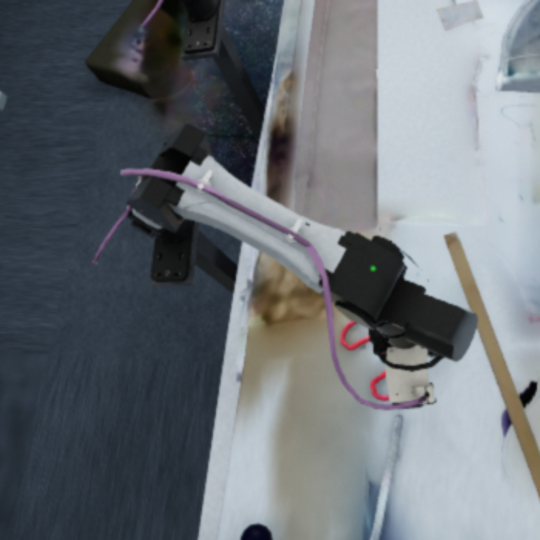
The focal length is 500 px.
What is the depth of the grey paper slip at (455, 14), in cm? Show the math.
Actual size ~ 7.3 cm
Edge pixels: (441, 19), (479, 7)
Size in pixels = sqrt((479 - 441)**2 + (19 - 7)**2) = 40 px
Distance from the camera = focal length * actual size / size in pixels = 500 * 7.3 / 40 = 91.2 cm
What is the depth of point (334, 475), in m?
0.774
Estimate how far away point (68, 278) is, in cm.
191.4
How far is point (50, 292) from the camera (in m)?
1.914
